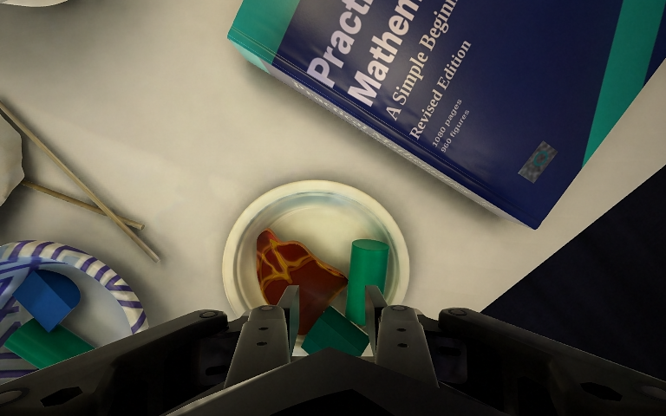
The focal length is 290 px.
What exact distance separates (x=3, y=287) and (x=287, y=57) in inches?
10.85

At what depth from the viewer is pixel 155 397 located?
2.99 inches

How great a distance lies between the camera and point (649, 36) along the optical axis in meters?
0.177

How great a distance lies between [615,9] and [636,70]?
39 millimetres

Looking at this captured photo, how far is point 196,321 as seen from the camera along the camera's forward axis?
90mm

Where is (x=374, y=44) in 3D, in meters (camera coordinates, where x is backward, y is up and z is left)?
(-0.175, 0.099, -0.025)

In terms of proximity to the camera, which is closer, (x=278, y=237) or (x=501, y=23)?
(x=501, y=23)

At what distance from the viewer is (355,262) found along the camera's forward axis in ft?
0.706

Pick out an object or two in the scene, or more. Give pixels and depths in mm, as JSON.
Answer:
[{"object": "wooden skewer", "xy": [55, 195], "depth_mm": 227}, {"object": "small blue block", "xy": [51, 296], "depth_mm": 225}, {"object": "wooden chopstick", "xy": [107, 209], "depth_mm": 226}]

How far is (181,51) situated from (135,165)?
0.095 metres

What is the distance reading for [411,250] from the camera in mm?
244

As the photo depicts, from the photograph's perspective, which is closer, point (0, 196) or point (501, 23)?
point (501, 23)

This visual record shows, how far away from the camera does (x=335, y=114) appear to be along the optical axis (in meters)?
0.224

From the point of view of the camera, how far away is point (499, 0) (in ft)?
0.564

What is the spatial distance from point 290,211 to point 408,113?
0.374 ft

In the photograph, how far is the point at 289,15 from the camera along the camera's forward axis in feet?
0.562

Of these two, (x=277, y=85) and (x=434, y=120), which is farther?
(x=277, y=85)

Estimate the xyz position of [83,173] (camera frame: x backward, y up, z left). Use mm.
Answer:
(-229, 27, 197)
